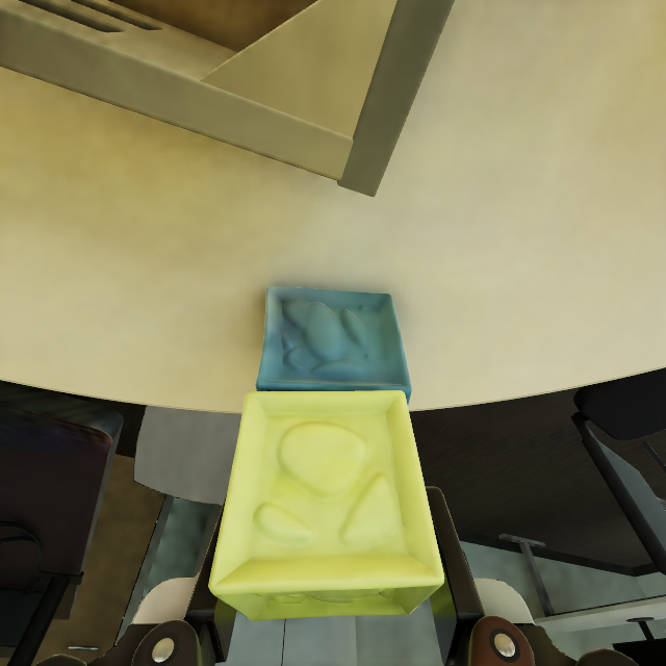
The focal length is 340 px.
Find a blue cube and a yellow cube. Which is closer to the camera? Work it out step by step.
Blue cube: pixel (293, 353), depth: about 13.0 cm
Yellow cube: pixel (347, 487), depth: about 9.3 cm
Depths: 9.3 < 13.0
Closer: yellow cube
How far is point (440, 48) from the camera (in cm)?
9.8
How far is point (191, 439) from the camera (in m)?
1.044
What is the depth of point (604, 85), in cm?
10.4
